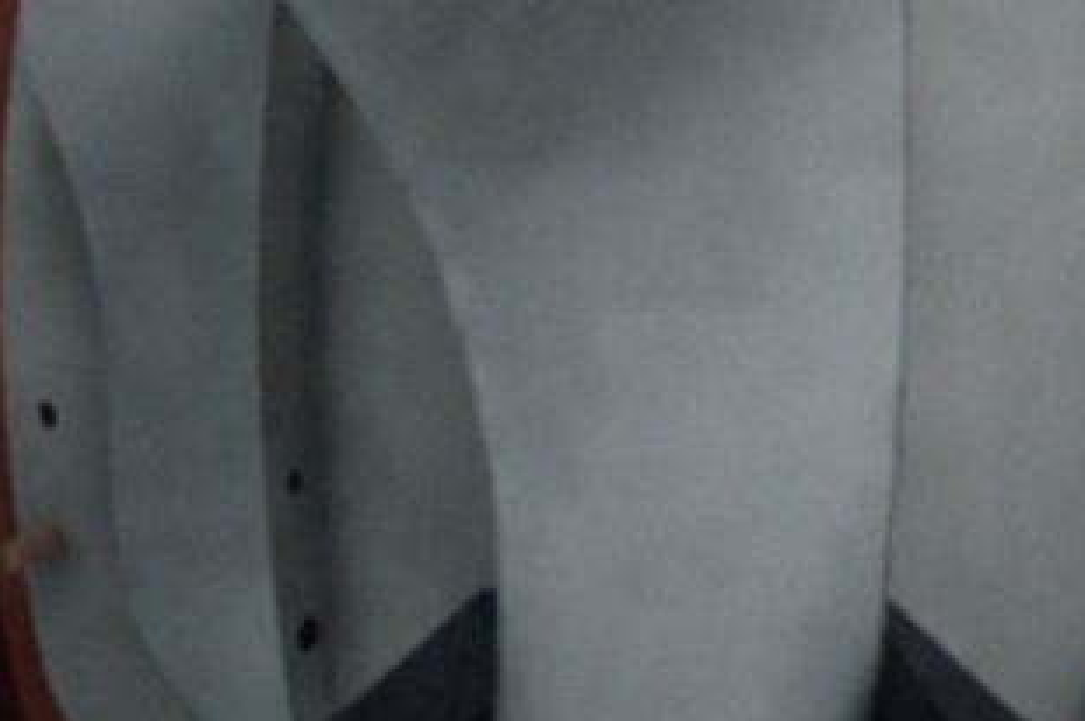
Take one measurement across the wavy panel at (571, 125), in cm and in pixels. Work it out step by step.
True span ≈ 5.7 cm
Edge pixels: (378, 139), (912, 103)
Span in pixels = √((912 - 378)² + (139 - 103)²) = 535 px
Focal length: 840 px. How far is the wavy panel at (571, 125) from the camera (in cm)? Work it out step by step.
Depth = focal length × true span / span in pixels = 840 × 5.7 / 535 = 8.9 cm
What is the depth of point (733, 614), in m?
0.09
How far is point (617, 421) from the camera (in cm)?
8.6
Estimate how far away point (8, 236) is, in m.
0.17
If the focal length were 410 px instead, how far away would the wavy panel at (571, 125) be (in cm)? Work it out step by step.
Depth = focal length × true span / span in pixels = 410 × 5.7 / 535 = 4.4 cm
